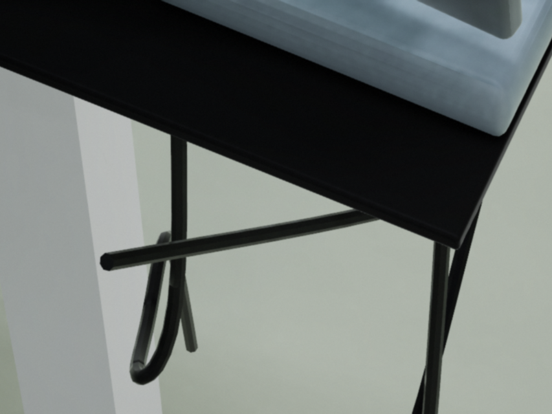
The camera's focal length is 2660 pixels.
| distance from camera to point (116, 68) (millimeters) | 507 |
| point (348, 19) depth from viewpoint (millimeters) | 493 |
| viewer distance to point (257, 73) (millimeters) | 505 |
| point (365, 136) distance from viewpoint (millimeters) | 493 |
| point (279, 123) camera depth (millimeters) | 496 |
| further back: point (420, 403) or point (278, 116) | point (420, 403) |
